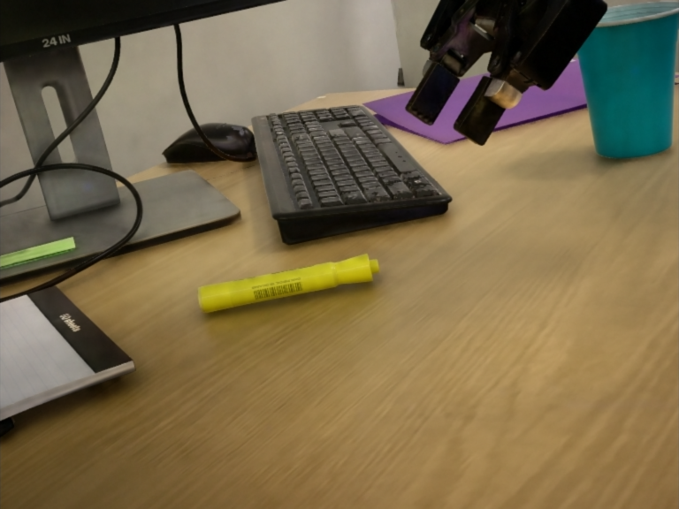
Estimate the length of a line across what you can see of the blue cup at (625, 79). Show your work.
Real size ≈ 7.3 cm
Edge pixels: (582, 79), (674, 79)
Apparent size = 674 - 582 = 92 px
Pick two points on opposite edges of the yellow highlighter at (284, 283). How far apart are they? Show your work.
Real size ≈ 9.2 cm
Edge pixels: (199, 300), (336, 273)
Apparent size = √((336 - 199)² + (300 - 273)²) = 140 px
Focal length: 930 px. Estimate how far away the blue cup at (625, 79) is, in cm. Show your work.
Distance from the camera = focal length · real size / apparent size = 930 · 7.3 / 92 = 73.8 cm
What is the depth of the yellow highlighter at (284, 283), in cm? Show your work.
Distance from the camera = focal length · real size / apparent size = 930 · 9.2 / 140 = 61.1 cm
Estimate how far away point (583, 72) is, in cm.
78.6
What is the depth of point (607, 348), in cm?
47.9
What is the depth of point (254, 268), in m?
0.69
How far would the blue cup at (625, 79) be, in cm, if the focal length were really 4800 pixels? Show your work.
Distance from the camera = focal length · real size / apparent size = 4800 · 7.3 / 92 = 380.9 cm
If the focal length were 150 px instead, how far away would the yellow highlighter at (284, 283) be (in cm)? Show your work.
Distance from the camera = focal length · real size / apparent size = 150 · 9.2 / 140 = 9.9 cm
